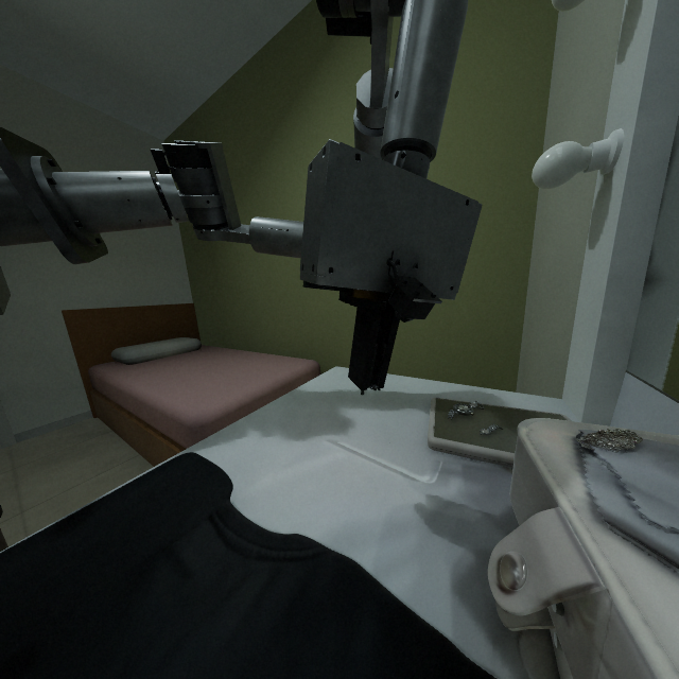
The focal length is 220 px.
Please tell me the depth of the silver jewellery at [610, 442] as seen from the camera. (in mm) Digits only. 115
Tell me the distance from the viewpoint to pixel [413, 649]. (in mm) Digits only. 131
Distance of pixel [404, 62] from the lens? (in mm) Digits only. 144
